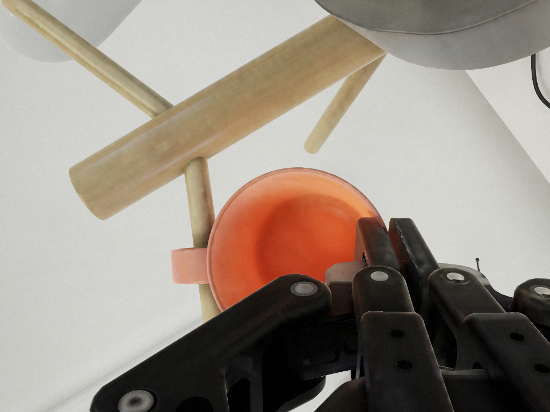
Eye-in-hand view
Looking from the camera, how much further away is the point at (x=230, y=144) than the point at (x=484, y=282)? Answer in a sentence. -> The point at (x=230, y=144) is farther from the camera than the point at (x=484, y=282) by 6.3 cm.
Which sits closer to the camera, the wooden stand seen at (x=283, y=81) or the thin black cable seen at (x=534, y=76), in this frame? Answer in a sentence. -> Of the wooden stand seen at (x=283, y=81) and the thin black cable seen at (x=534, y=76), the one in front from the camera's view is the wooden stand.
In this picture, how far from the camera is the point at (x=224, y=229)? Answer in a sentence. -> The z-distance from the camera to the point at (x=224, y=229) is 18.2 cm.
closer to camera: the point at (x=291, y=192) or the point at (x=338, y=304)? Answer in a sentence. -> Checking the point at (x=291, y=192) against the point at (x=338, y=304), the one with less depth is the point at (x=338, y=304).
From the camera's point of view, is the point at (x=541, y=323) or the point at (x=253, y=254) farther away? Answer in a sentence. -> Comparing the point at (x=253, y=254) with the point at (x=541, y=323), the object at greater depth is the point at (x=253, y=254).
